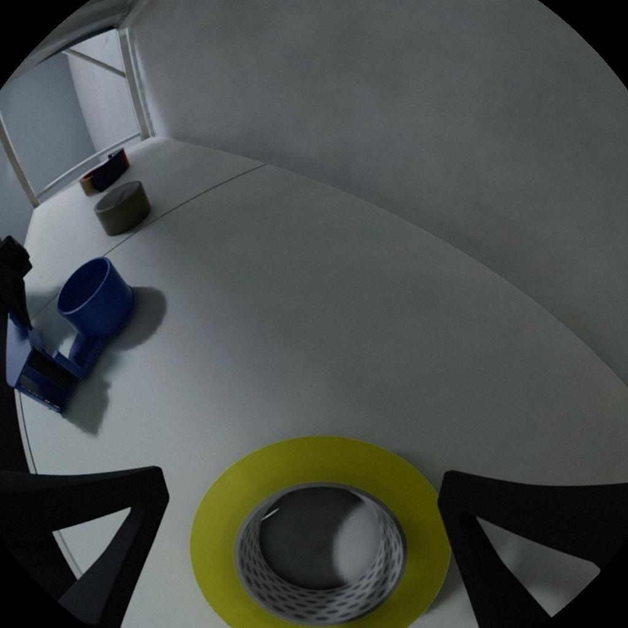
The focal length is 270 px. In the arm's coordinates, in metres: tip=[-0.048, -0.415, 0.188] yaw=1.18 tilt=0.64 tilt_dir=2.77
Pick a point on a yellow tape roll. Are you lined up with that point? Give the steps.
Yellow tape roll: at (254, 585)
Going straight down, the gripper lands at: (308, 489)
Gap right in the image ≈ -0.026 m
Gap up in the image ≈ -0.056 m
Image right, in the arm's axes = (cos(yaw), sin(yaw)) = (cos(1.18), sin(1.18)) = (0.381, 0.925)
Image up, in the arm's axes = (-sin(yaw), cos(yaw)) = (-0.925, 0.381)
Move = gap right * image right + gap up * image up = -0.026 * (0.381, 0.925) + (-0.056) * (-0.925, 0.381) = (0.042, -0.045) m
Target = tip + move = (-0.048, -0.415) + (0.042, -0.045) = (-0.006, -0.460) m
Distance to move = sqrt(0.042^2 + (-0.045)^2) = 0.062 m
Lined up (within 0.02 m)? 0.062 >= 0.02, so no
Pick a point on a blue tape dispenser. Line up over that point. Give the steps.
Blue tape dispenser: at (35, 371)
Going straight down, the gripper lands at: (308, 489)
Gap right in the image ≈ -0.279 m
Gap up in the image ≈ 0.049 m
Image right, in the arm's axes = (cos(yaw), sin(yaw)) = (cos(1.18), sin(1.18)) = (0.381, 0.925)
Image up, in the arm's axes = (-sin(yaw), cos(yaw)) = (-0.925, 0.381)
Move = gap right * image right + gap up * image up = -0.279 * (0.381, 0.925) + 0.049 * (-0.925, 0.381) = (-0.152, -0.239) m
Target = tip + move = (-0.048, -0.415) + (-0.152, -0.239) = (-0.200, -0.654) m
Distance to move = sqrt((-0.152)^2 + (-0.239)^2) = 0.283 m
Lined up to begin with (within 0.02 m)? 0.283 >= 0.02, so no
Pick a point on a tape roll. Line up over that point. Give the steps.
Tape roll: at (134, 199)
Going straight down, the gripper lands at: (308, 489)
Gap right in the image ≈ -0.254 m
Gap up in the image ≈ 0.310 m
Image right, in the arm's axes = (cos(yaw), sin(yaw)) = (cos(1.18), sin(1.18)) = (0.381, 0.925)
Image up, in the arm's axes = (-sin(yaw), cos(yaw)) = (-0.925, 0.381)
Move = gap right * image right + gap up * image up = -0.254 * (0.381, 0.925) + 0.310 * (-0.925, 0.381) = (-0.384, -0.117) m
Target = tip + move = (-0.048, -0.415) + (-0.384, -0.117) = (-0.432, -0.532) m
Distance to move = sqrt((-0.384)^2 + (-0.117)^2) = 0.401 m
Lined up to begin with (within 0.02 m)? 0.401 >= 0.02, so no
